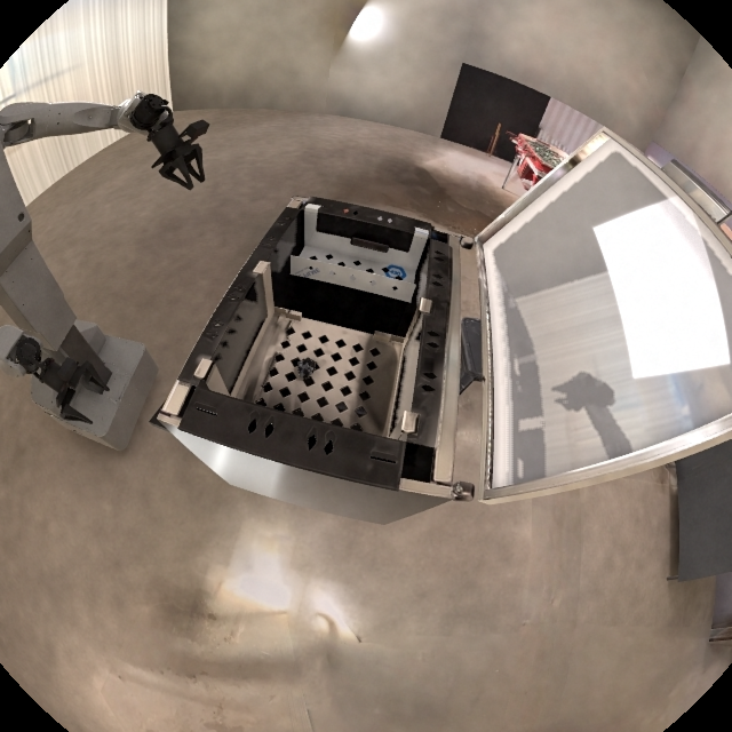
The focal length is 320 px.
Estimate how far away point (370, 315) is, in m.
0.771
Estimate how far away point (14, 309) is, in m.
0.588
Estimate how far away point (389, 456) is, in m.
0.338
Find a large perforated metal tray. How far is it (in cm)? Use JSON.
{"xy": [262, 345], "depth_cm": 51.9}
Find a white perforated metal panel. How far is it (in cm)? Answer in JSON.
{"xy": [383, 285], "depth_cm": 56.6}
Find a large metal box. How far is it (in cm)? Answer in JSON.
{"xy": [601, 327], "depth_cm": 29.0}
